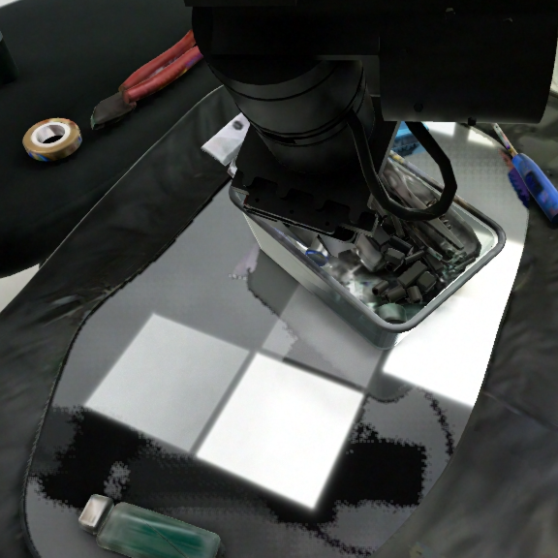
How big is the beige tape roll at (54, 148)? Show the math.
Actual span ≈ 5.0 cm
Opposite edges: (25, 148), (79, 130)
Span in pixels = √((79 − 25)² + (148 − 130)²) = 57 px
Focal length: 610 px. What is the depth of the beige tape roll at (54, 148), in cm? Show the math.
Distance = focal length × actual span ÷ span in pixels = 610 × 5.0 ÷ 57 = 53.5 cm
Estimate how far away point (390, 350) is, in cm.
40.0
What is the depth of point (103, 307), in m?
0.420
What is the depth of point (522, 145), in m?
0.522
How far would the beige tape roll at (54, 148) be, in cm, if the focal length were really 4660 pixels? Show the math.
Distance = focal length × actual span ÷ span in pixels = 4660 × 5.0 ÷ 57 = 408.8 cm
